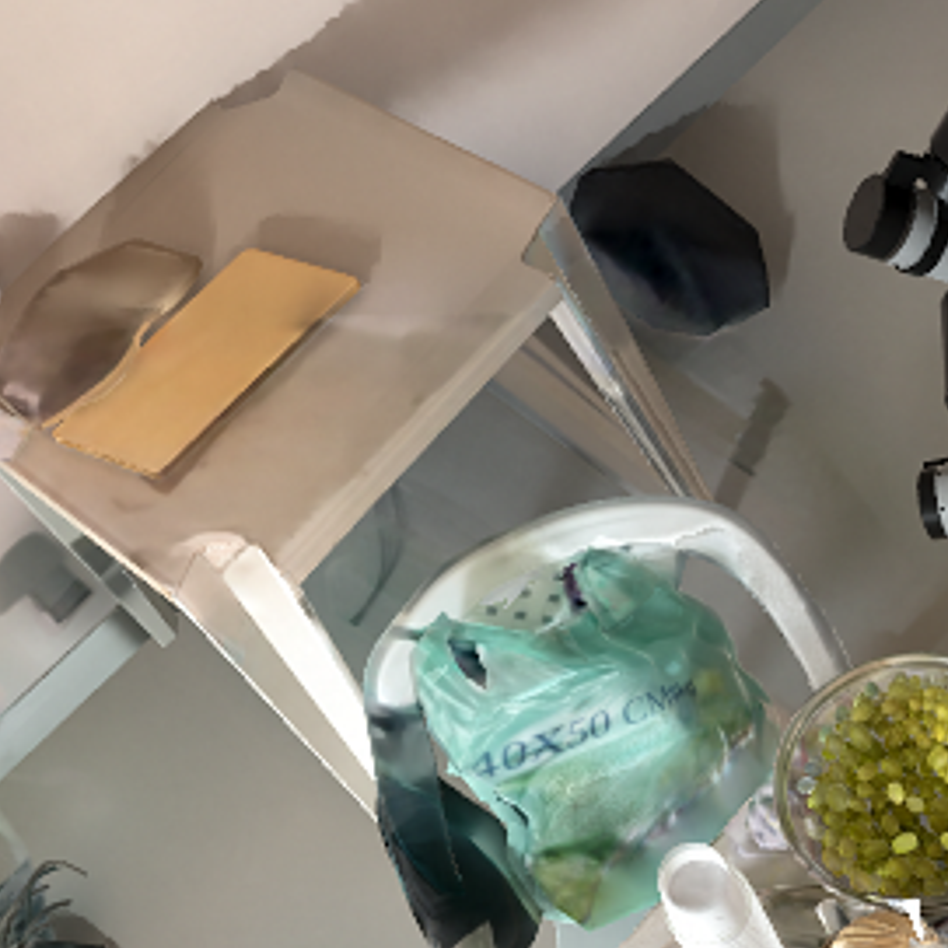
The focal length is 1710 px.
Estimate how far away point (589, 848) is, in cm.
190.2
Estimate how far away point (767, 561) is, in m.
1.93
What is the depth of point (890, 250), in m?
1.57
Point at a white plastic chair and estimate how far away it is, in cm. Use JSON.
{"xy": [540, 557], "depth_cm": 192.1}
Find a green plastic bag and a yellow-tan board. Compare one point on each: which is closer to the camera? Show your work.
Green plastic bag: at (536, 750), depth: about 183.7 cm
Yellow-tan board: at (211, 348), depth: about 218.1 cm
Comparison: 183.7 < 218.1
Closer to the camera: green plastic bag
